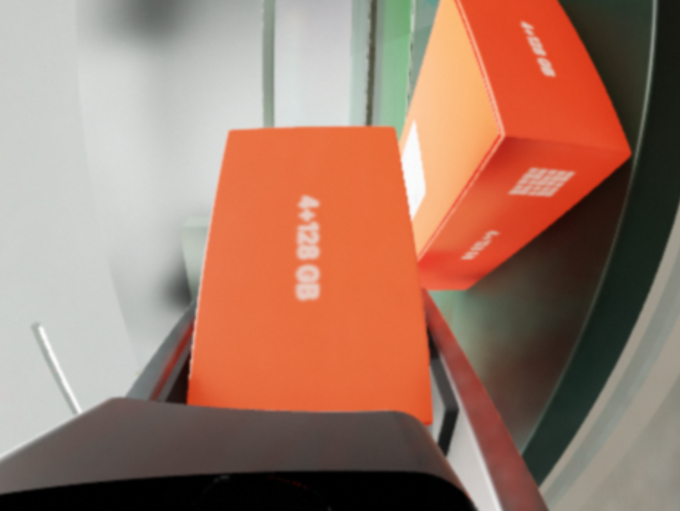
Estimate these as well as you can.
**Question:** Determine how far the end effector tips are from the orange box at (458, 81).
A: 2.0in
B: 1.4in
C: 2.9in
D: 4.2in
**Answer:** D

